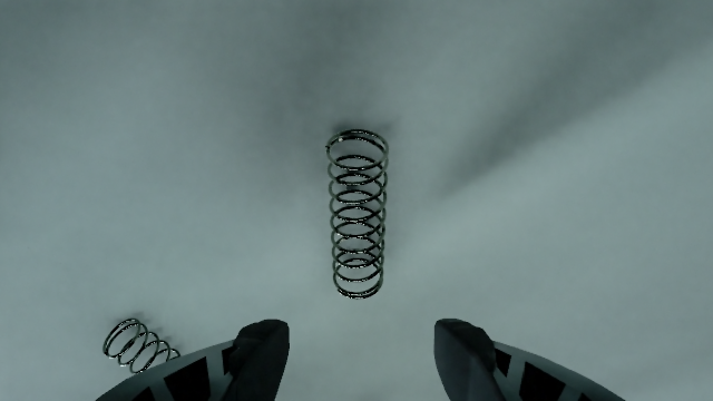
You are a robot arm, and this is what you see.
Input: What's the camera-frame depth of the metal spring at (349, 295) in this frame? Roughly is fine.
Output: I'd say 16 centimeters.
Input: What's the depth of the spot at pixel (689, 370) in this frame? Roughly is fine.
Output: I'd say 21 centimeters.
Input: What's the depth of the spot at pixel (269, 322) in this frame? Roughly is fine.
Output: I'd say 11 centimeters.
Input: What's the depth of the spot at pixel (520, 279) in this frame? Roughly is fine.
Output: I'd say 17 centimeters.
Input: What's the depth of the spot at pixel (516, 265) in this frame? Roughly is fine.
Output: I'd say 17 centimeters.
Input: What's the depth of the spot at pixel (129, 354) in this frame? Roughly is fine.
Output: I'd say 21 centimeters.
